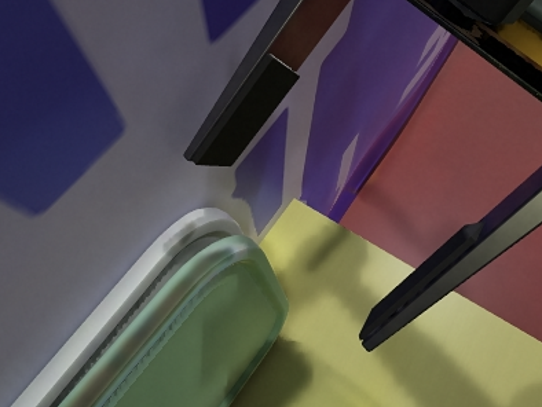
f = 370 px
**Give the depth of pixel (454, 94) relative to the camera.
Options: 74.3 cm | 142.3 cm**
142.3 cm

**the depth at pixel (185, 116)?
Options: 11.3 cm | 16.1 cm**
16.1 cm

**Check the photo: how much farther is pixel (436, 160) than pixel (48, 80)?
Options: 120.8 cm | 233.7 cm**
120.8 cm

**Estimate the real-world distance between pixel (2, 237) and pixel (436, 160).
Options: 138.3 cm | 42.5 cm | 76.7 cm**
138.3 cm

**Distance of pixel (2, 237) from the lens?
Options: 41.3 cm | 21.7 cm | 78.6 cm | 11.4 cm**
11.4 cm

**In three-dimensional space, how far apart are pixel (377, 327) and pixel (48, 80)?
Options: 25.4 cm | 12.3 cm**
12.3 cm

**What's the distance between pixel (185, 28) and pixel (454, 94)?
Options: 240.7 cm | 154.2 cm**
154.2 cm

